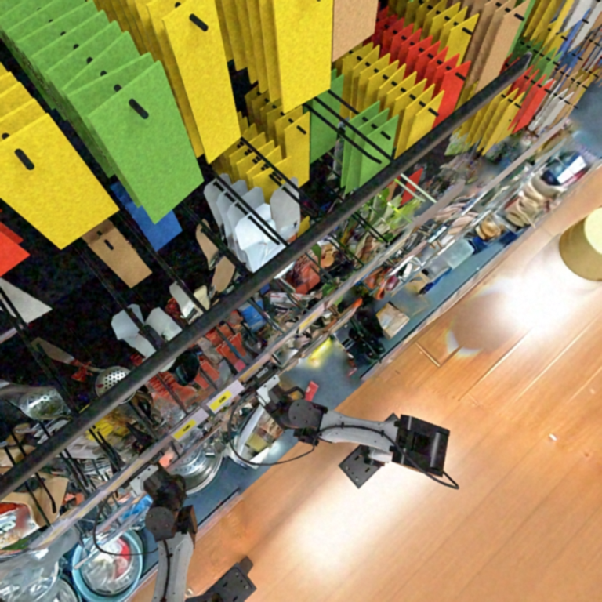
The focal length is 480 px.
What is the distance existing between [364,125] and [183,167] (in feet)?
1.255

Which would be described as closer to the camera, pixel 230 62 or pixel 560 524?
pixel 230 62

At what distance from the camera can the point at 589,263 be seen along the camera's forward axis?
200.9 cm

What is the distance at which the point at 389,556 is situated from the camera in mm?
1764

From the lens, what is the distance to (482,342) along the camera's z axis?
2.024m

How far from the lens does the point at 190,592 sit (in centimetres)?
174.0

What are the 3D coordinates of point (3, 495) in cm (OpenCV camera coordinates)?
(-34.6, 22.6, 56.1)

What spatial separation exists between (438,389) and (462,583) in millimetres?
693

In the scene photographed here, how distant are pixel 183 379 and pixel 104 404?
0.944ft

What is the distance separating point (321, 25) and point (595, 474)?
6.592ft

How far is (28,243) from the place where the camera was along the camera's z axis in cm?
73.2

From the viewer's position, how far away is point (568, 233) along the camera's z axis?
82.51 inches

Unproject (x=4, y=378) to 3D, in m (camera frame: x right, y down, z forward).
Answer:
(-0.581, 0.151, 0.944)

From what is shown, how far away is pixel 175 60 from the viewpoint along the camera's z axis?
0.404m

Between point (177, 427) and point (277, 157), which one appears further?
point (177, 427)

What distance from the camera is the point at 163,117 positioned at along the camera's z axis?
0.390m

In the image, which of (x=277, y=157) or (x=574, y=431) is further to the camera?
(x=574, y=431)
